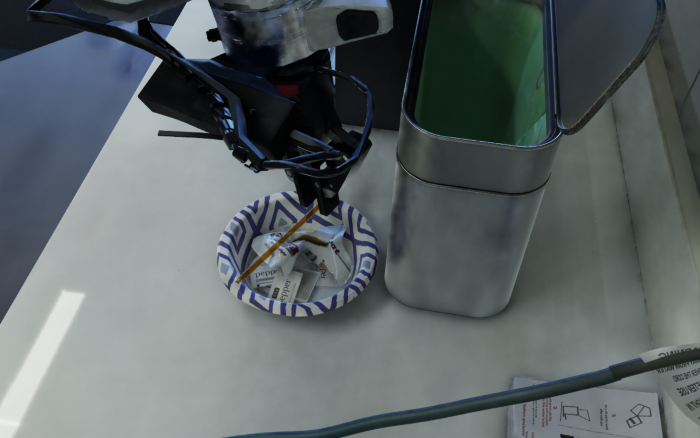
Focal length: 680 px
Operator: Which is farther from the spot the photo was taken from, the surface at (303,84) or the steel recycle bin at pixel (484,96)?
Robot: steel recycle bin at pixel (484,96)
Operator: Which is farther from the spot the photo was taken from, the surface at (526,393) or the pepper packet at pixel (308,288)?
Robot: pepper packet at pixel (308,288)
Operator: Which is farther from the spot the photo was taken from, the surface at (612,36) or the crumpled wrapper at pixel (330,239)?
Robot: crumpled wrapper at pixel (330,239)
